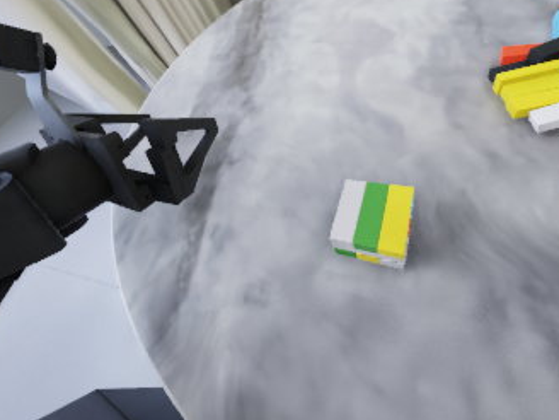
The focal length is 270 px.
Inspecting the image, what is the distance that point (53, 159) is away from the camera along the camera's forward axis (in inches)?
7.47

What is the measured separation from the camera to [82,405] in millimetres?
301

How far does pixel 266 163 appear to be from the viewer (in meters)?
0.295

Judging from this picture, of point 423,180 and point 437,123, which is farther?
point 437,123

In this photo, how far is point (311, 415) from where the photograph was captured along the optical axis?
0.182 m

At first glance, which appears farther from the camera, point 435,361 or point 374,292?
point 374,292

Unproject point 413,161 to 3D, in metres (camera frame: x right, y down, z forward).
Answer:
(0.120, -0.046, 0.235)

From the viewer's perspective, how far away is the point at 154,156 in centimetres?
20.1

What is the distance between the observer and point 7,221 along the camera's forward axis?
164mm

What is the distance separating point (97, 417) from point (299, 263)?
0.249m

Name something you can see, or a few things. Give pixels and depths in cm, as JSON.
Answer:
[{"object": "white block", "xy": [346, 204], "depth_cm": 20.3}, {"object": "yellow block", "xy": [399, 227], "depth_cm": 18.2}]

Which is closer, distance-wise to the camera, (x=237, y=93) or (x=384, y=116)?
(x=384, y=116)

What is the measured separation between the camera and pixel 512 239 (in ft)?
0.603

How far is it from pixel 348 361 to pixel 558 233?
0.160 metres

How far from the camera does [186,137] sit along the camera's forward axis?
369 millimetres

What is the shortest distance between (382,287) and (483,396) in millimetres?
72

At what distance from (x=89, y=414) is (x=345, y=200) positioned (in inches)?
12.59

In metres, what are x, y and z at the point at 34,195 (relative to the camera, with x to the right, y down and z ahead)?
(-0.156, -0.012, 0.179)
